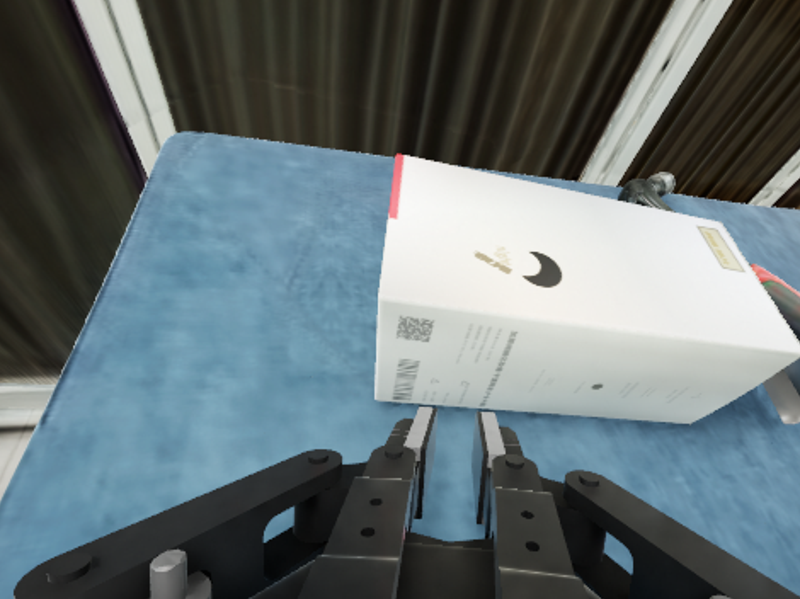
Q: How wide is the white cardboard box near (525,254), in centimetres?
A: ~12.3 cm
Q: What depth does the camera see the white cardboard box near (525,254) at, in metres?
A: ~0.190 m
